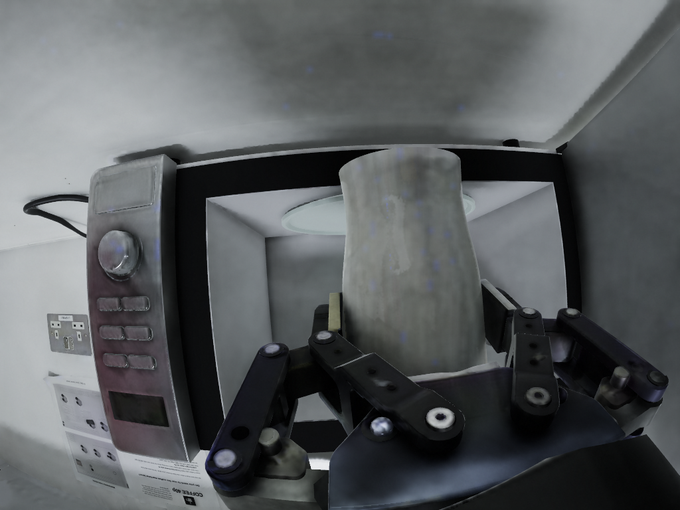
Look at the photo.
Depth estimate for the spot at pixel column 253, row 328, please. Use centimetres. 35.0 centimetres
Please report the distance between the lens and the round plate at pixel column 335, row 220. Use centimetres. 35.4 centimetres
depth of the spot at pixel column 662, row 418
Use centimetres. 10.7 centimetres
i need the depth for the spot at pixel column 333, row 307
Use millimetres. 139 millimetres
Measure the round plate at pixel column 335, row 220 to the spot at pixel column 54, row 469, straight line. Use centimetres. 96.2 centimetres
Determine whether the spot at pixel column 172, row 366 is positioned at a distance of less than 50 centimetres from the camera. yep
